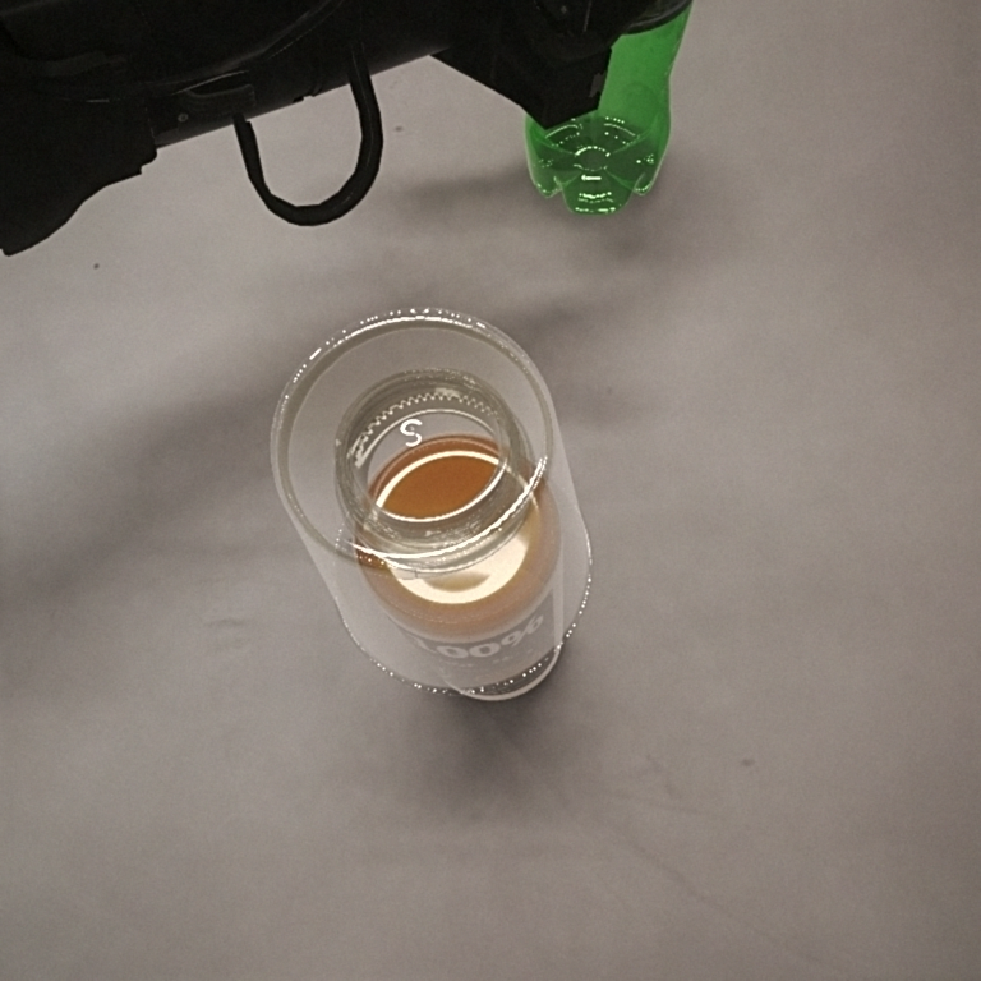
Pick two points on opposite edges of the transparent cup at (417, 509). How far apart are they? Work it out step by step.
True span ≈ 5.2 cm
Opposite edges: (314, 560), (562, 440)
Span in the image = √((562 - 314)² + (560 - 440)²) = 276 px
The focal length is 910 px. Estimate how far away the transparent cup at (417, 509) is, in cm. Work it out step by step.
Distance from the camera = focal length · true span / span in the image = 910 · 5.2 / 276 = 17.1 cm
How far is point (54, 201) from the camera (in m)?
0.231
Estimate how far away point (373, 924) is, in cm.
31.5
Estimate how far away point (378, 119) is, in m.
0.261
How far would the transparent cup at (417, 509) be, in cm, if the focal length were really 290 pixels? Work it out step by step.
Distance from the camera = focal length · true span / span in the image = 290 · 5.2 / 276 = 5.5 cm
